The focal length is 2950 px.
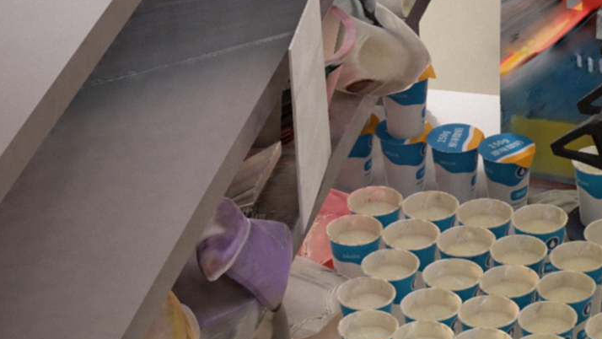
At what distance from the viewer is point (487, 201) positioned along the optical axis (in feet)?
12.266

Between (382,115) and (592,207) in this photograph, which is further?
(382,115)

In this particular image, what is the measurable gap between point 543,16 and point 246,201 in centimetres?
54.0

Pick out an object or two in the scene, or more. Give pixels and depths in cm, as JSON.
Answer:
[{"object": "purple container", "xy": [248, 260], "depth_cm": 328.8}]

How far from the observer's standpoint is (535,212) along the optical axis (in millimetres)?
3724

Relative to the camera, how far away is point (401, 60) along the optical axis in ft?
12.211

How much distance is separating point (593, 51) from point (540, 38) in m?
0.072

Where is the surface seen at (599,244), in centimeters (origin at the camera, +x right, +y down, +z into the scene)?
(37.4, 9.4, 369.3)

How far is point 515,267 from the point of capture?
11.815 ft

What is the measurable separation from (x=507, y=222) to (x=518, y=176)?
156 mm

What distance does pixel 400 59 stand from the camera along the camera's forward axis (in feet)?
12.209

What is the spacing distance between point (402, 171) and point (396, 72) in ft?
0.739

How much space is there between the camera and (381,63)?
3.697 metres

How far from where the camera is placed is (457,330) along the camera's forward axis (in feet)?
11.826

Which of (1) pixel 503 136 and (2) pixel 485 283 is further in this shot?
(1) pixel 503 136

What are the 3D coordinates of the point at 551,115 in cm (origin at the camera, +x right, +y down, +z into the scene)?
(32.8, -7.1, 385.9)

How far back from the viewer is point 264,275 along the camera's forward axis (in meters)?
3.315

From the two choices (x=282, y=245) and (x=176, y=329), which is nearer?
(x=176, y=329)
